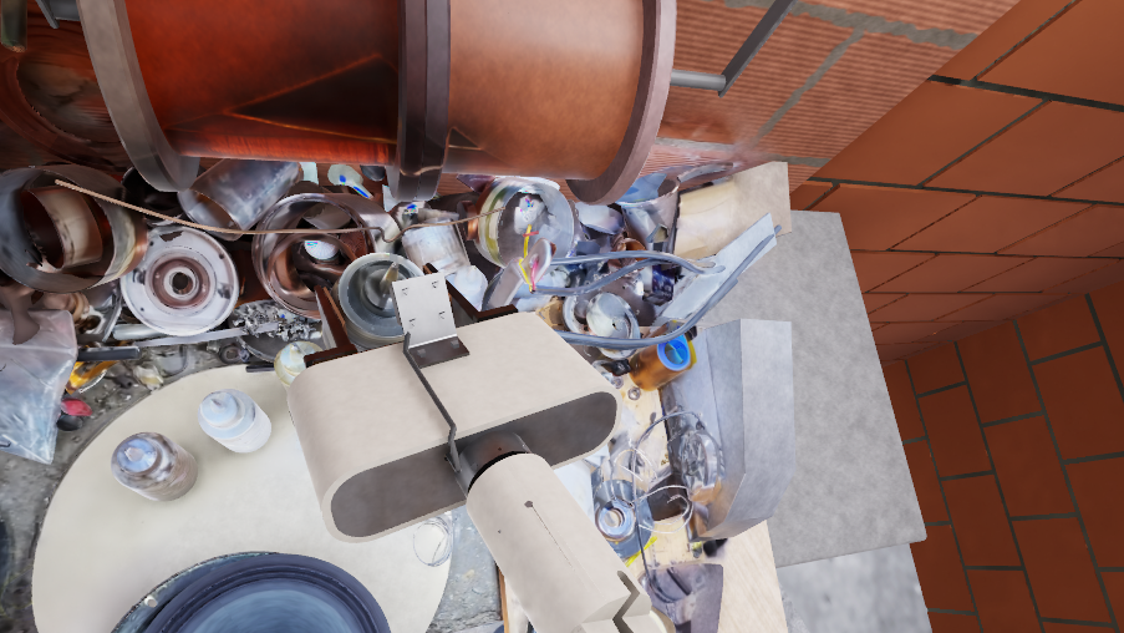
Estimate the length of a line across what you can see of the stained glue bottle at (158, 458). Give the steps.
True size ≈ 5.7 cm
Edge pixels: (139, 494), (169, 438)
Size in pixels = √((169 − 139)² + (494 − 438)²) = 64 px
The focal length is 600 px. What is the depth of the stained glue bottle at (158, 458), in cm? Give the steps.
Depth = focal length × true size / size in pixels = 600 × 5.7 / 64 = 53.4 cm
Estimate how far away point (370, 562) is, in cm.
61.5
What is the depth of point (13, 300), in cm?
54.4
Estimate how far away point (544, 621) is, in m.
0.22
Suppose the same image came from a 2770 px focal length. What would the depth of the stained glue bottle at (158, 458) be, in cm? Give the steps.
Depth = focal length × true size / size in pixels = 2770 × 5.7 / 64 = 246.7 cm
